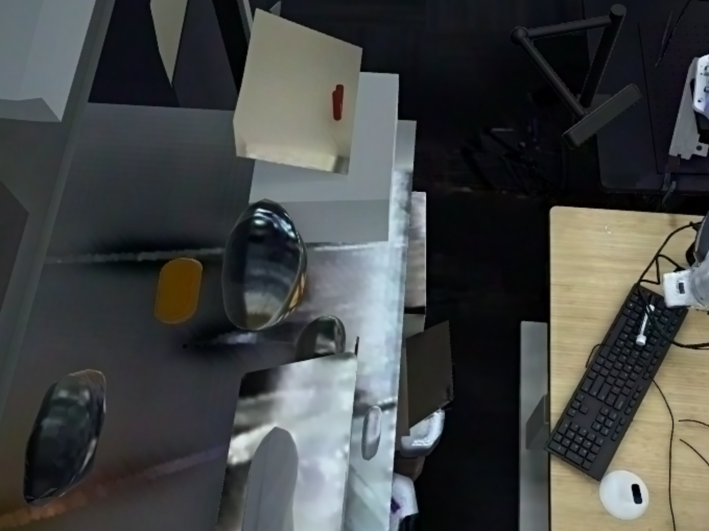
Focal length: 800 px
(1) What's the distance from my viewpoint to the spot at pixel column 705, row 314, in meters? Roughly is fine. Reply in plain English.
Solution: The distance from the camera to the spot at pixel column 705, row 314 is 1.8 m.
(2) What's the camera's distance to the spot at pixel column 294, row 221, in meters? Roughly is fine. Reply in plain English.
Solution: Seen from the camera, the spot at pixel column 294, row 221 lies at a depth of 1.7 m.
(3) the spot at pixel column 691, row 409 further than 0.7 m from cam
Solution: Yes
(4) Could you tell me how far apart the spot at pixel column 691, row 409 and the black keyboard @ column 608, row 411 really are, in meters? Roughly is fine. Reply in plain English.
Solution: The spot at pixel column 691, row 409 and the black keyboard @ column 608, row 411 are 0.2 m apart.
